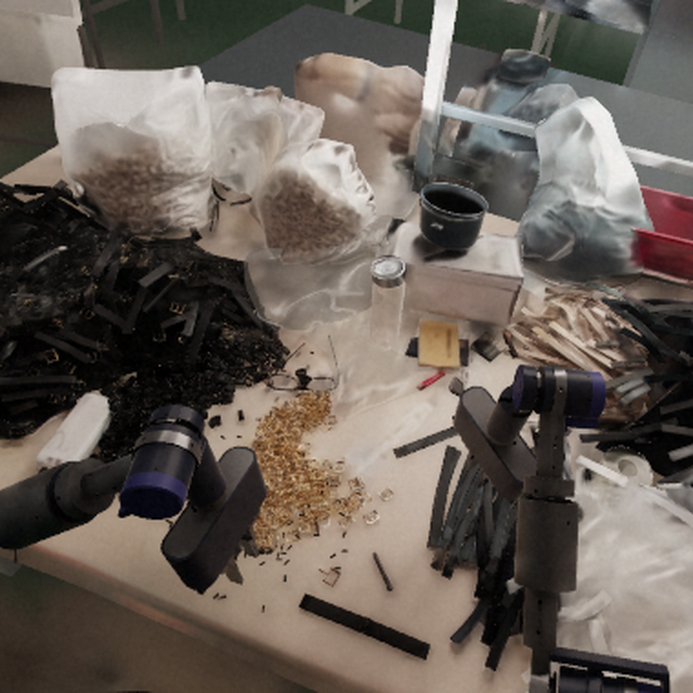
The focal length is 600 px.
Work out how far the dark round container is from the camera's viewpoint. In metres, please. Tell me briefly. About 1.33 m from the camera.
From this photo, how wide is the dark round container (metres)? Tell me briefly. 0.14 m
